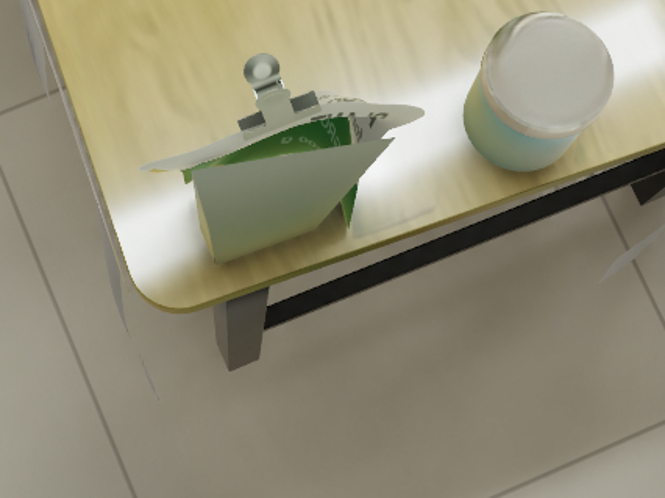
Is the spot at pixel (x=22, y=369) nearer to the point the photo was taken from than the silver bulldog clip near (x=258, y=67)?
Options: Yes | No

No

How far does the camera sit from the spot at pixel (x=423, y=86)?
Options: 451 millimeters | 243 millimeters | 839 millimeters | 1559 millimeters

839 millimeters

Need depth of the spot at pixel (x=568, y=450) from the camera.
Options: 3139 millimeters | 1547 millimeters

1547 millimeters

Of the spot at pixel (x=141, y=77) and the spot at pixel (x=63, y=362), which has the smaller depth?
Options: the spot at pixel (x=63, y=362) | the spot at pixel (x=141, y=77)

the spot at pixel (x=141, y=77)

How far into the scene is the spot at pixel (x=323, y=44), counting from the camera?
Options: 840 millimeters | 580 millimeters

840 millimeters

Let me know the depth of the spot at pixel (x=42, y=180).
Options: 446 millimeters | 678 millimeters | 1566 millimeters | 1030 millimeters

1566 millimeters

